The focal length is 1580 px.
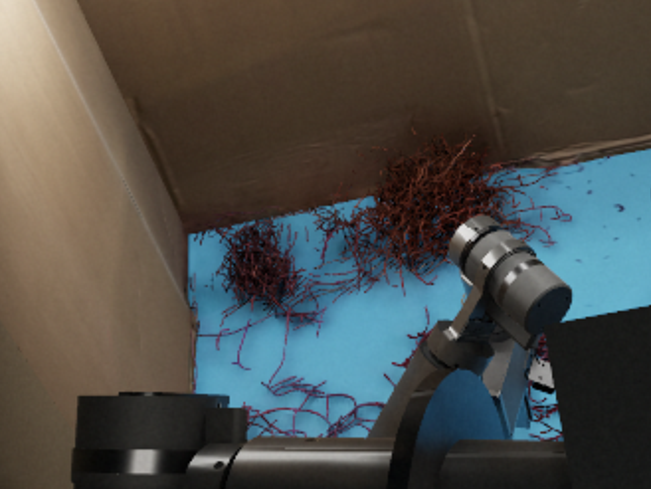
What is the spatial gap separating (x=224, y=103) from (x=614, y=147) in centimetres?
49.5

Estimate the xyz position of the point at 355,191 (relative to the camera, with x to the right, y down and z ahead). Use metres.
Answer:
(0.038, -0.069, 2.033)

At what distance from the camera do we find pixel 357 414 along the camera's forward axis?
1.84 meters

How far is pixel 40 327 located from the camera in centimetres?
143.3

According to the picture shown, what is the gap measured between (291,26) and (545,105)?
34.1cm

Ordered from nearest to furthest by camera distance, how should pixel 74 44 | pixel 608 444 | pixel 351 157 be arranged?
pixel 608 444, pixel 74 44, pixel 351 157

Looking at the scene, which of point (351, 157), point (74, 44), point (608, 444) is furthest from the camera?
point (351, 157)

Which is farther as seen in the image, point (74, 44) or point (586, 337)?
point (74, 44)

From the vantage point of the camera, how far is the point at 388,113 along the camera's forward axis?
1.93 meters

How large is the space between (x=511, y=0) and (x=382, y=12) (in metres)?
0.15

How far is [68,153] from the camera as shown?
1610mm

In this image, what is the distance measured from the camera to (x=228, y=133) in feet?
6.38

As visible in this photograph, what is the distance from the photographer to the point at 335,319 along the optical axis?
192.9 cm

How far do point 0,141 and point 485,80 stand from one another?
68.4 centimetres

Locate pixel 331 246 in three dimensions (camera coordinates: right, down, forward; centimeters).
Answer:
(0.8, 0.2, 200.4)

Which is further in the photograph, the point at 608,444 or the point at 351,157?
the point at 351,157

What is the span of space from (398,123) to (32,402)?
72.1cm

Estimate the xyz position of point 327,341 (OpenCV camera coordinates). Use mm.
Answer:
(3, 116, 1912)

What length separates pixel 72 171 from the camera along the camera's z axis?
63.51 inches

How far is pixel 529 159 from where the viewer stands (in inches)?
78.66

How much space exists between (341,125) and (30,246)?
0.59 meters

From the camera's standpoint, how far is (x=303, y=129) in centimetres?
194.6
